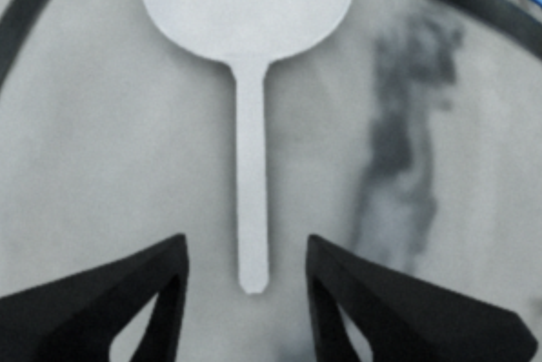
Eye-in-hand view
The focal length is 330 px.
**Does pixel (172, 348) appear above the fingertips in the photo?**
no

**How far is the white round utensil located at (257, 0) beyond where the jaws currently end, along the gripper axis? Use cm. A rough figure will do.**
around 11 centimetres

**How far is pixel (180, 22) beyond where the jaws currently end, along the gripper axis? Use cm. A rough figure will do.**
around 9 centimetres

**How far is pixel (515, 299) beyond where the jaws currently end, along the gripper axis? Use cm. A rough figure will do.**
around 2 centimetres

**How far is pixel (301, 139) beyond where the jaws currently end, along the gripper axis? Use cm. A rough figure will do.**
around 7 centimetres

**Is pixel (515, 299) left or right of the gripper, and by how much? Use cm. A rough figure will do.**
right: 16 centimetres

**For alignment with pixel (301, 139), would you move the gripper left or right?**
right

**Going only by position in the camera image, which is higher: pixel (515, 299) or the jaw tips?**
the jaw tips

